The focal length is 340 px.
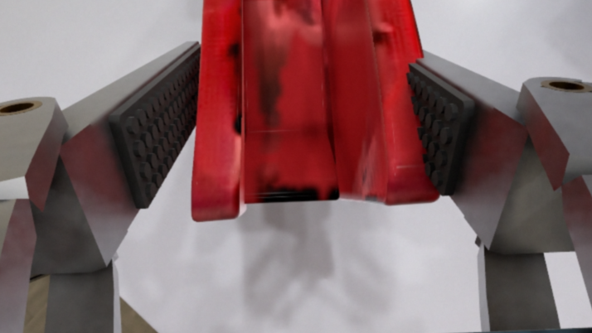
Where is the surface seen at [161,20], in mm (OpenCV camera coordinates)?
(-84, -91, 208)

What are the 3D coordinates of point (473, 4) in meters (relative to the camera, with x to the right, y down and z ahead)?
(0.110, -0.101, 0.210)

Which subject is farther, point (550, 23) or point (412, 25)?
point (550, 23)

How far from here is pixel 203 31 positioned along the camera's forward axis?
0.093 metres

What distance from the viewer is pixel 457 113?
6.1 centimetres

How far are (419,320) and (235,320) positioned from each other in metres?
0.111

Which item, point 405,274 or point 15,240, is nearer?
point 15,240

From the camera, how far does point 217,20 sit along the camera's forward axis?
94 millimetres

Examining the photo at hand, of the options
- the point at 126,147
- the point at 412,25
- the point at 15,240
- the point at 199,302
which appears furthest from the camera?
the point at 199,302

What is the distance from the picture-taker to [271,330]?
20.3cm

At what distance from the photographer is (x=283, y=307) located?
20.3cm

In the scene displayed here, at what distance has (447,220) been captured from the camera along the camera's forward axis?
206mm

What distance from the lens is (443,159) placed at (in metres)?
0.066

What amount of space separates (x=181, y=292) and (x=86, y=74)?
0.147 metres

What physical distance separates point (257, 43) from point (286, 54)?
0.014 metres

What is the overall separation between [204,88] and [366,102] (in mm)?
46

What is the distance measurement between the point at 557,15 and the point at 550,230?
8.82 inches

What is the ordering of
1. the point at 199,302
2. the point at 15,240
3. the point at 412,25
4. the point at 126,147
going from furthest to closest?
the point at 199,302
the point at 412,25
the point at 126,147
the point at 15,240

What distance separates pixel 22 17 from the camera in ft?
0.680

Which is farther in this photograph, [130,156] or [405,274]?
[405,274]

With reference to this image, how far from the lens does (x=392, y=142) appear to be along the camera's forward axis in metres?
0.077

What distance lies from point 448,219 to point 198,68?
170 millimetres

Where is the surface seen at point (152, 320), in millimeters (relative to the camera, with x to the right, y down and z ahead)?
(-86, 93, 202)
